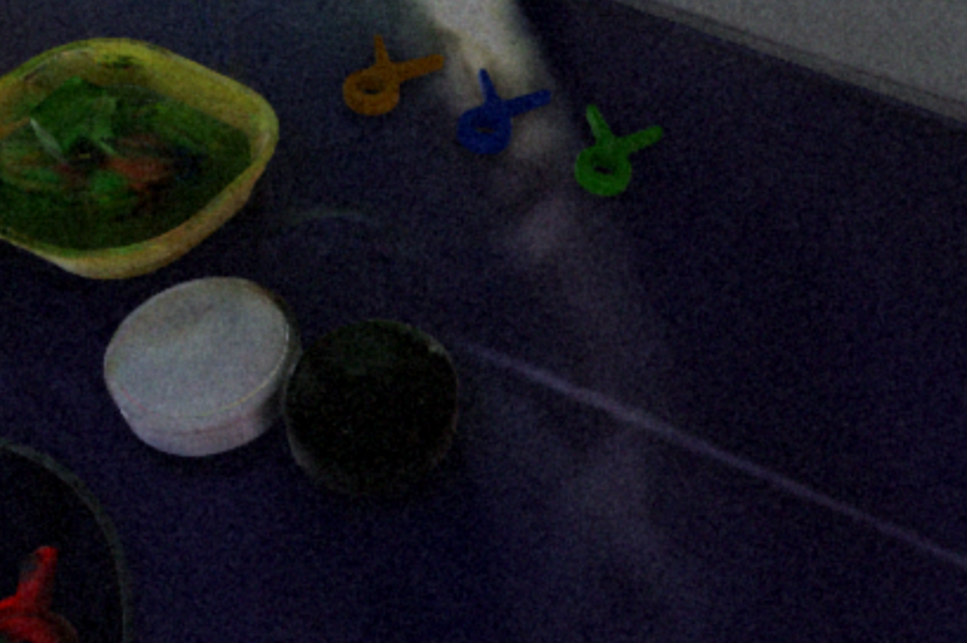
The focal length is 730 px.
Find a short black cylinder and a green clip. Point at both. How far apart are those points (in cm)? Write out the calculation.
Short black cylinder: pixel (360, 438), depth ≈ 55.0 cm
Green clip: pixel (592, 180), depth ≈ 83.2 cm
Difference across the image ≈ 28.0 cm
Depth difference = 83.2 - 55.0 = 28.2 cm
Straight-line distance = sqrt(difference across the image^2 + depth difference^2) = sqrt(28.0^2 + 28.2^2) = 39.7 cm
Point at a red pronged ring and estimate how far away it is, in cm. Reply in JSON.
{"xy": [60, 637], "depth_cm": 44.6}
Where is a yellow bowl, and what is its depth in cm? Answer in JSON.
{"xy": [112, 62], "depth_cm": 76.2}
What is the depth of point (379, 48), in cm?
94.3
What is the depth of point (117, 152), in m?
0.647
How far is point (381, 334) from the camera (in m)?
0.616
